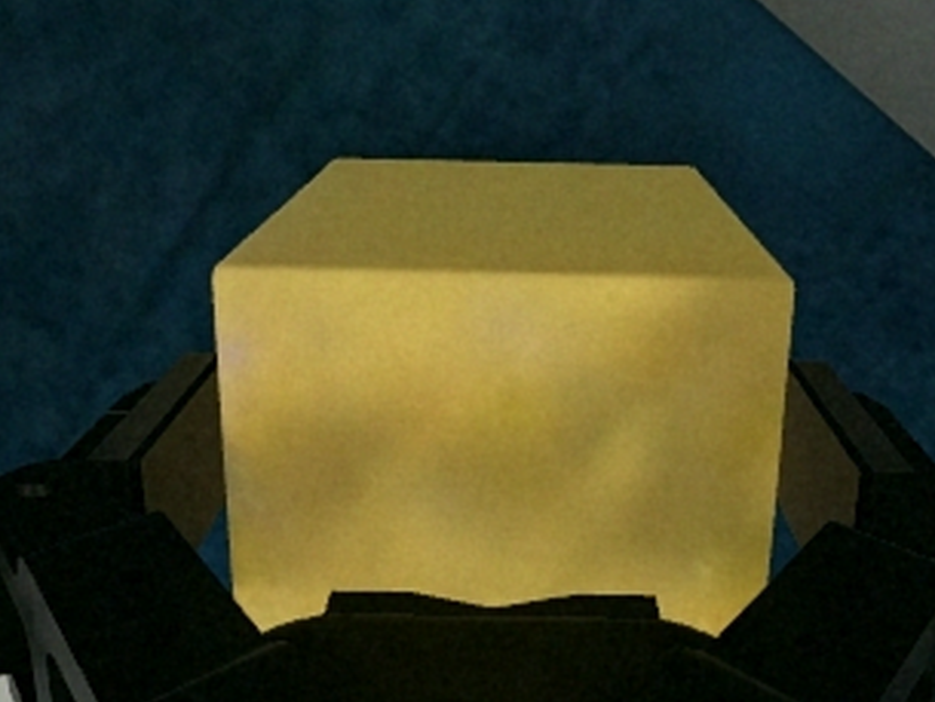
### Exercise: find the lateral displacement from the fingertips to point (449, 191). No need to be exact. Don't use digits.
Left one centimetre

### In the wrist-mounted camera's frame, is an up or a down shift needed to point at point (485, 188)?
Up

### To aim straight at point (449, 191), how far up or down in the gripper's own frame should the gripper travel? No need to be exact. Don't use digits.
Up three centimetres

